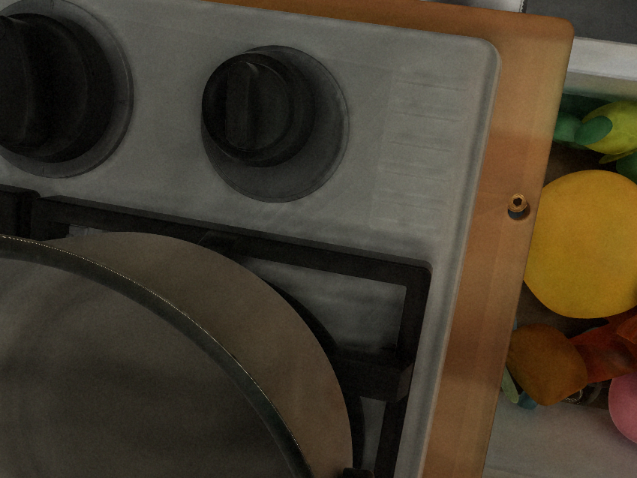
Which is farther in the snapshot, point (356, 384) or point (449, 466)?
point (449, 466)

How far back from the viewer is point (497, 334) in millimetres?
187

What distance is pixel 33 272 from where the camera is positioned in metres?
0.159

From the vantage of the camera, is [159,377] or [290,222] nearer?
[159,377]

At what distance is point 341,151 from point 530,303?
0.495 ft

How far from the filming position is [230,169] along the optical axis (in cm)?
18.3

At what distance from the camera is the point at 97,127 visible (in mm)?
187

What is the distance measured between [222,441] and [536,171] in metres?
0.131

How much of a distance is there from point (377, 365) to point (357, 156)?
0.218 feet

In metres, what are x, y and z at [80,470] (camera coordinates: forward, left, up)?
(0.172, 0.072, -0.071)

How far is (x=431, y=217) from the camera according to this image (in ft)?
0.566

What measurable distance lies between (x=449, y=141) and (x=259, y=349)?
0.312 ft

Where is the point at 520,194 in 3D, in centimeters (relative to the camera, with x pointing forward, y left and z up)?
(17.9, -6.8, 1.5)

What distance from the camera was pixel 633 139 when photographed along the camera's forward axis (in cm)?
20.8

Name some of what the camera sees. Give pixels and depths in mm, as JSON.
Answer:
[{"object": "brown toy", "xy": [539, 360], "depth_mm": 234}, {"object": "stove knob", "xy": [58, 97], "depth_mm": 182}]

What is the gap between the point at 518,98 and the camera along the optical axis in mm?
176

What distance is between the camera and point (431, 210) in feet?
0.565

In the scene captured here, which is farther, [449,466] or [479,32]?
[449,466]
